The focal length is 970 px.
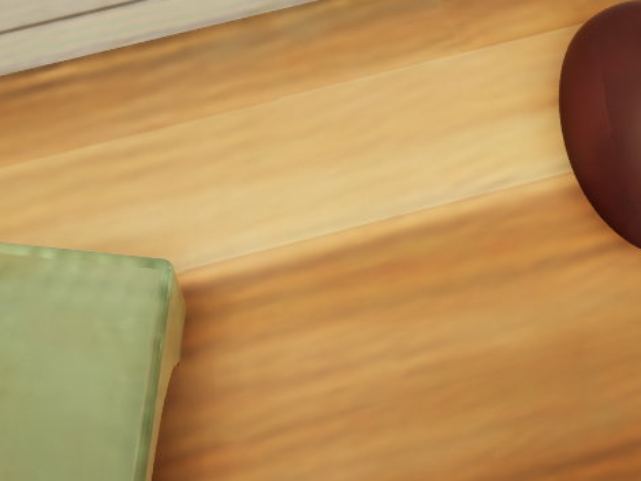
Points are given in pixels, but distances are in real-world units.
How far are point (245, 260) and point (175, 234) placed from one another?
13mm

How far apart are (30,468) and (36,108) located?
7.4 centimetres

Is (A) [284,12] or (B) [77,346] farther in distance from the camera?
(A) [284,12]

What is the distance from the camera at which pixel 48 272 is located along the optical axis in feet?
0.46

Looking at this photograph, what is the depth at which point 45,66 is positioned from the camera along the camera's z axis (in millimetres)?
182

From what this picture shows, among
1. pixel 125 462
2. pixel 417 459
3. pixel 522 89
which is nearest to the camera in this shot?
pixel 125 462

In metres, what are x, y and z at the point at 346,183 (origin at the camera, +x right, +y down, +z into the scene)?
(0.005, -0.010, 0.179)

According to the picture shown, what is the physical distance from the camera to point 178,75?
0.18 meters

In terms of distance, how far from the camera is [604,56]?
0.18 meters

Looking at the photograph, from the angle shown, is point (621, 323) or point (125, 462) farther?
point (621, 323)

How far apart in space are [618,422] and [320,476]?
0.169 feet

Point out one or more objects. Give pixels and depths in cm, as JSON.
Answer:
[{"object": "green arch block", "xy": [97, 380], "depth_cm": 13.7}]

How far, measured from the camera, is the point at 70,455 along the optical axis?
134mm

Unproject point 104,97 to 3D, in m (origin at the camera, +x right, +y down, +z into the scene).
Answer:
(-0.041, -0.027, 0.181)

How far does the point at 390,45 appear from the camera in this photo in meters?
0.19

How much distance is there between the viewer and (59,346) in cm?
13.8

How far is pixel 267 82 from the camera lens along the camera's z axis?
18.4cm

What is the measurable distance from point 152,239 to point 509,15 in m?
0.08
